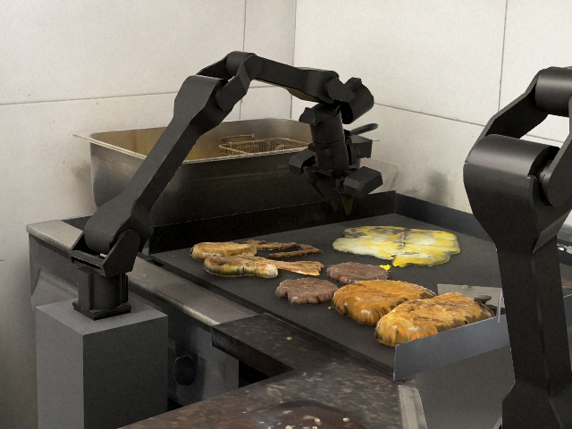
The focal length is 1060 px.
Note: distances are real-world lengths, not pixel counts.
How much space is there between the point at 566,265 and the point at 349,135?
44.5 cm

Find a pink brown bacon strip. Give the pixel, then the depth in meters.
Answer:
(310, 270), 1.750 meters

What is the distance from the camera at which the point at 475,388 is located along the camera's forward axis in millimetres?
1606

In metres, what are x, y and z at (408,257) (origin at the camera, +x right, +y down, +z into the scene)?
(0.214, 0.076, 1.853)

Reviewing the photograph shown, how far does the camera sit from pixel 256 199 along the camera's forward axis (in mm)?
1963

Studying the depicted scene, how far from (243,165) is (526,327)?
1072mm

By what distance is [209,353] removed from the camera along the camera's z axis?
1622 millimetres

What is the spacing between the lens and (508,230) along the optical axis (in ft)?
2.814

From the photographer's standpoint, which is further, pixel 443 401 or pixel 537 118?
pixel 443 401

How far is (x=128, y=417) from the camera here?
1540 millimetres

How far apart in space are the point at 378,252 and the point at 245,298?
341 mm

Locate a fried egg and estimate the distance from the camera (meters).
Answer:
(372, 231), 2.015 meters

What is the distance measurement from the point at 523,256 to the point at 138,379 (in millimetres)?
811

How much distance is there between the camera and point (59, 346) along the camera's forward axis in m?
1.519

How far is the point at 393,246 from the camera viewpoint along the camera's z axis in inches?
75.55

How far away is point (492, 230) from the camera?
87.4cm

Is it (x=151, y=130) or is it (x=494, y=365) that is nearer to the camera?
(x=494, y=365)

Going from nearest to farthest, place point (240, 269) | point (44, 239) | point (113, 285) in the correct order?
1. point (113, 285)
2. point (240, 269)
3. point (44, 239)

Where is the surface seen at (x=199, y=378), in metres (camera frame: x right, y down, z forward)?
(-0.133, 0.253, 1.640)
